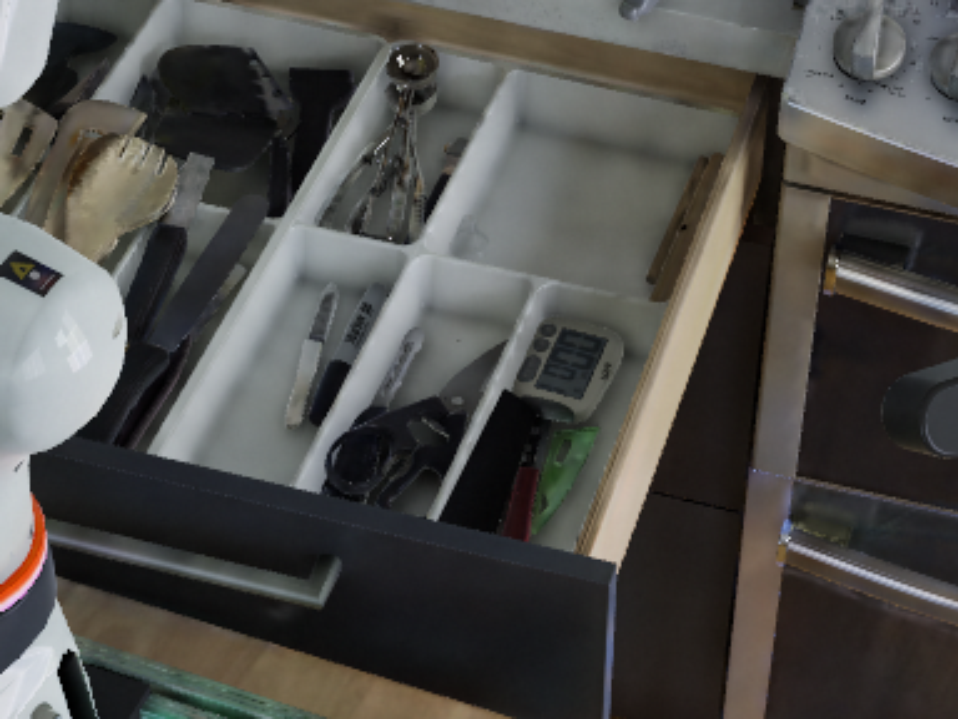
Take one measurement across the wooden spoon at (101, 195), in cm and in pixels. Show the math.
True size ≈ 8.7 cm
Opposite edges: (67, 220), (164, 152)
Size in pixels = sqrt((164 - 67)^2 + (220 - 152)^2) = 118 px
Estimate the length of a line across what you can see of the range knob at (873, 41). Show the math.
True size ≈ 5.2 cm
Opposite edges: (837, 67), (897, 24)
Size in pixels = sqrt((897 - 837)^2 + (67 - 24)^2) = 74 px
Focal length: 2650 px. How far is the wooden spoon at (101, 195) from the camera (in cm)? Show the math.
Depth = focal length * true size / size in pixels = 2650 * 8.7 / 118 = 195.4 cm
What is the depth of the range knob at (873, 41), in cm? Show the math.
Depth = focal length * true size / size in pixels = 2650 * 5.2 / 74 = 186.2 cm
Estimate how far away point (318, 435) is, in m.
1.733
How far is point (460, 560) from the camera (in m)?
1.585
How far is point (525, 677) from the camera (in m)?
1.646
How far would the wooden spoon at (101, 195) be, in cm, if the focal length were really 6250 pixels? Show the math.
Depth = focal length * true size / size in pixels = 6250 * 8.7 / 118 = 460.8 cm
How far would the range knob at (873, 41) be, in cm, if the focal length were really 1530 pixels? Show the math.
Depth = focal length * true size / size in pixels = 1530 * 5.2 / 74 = 107.5 cm
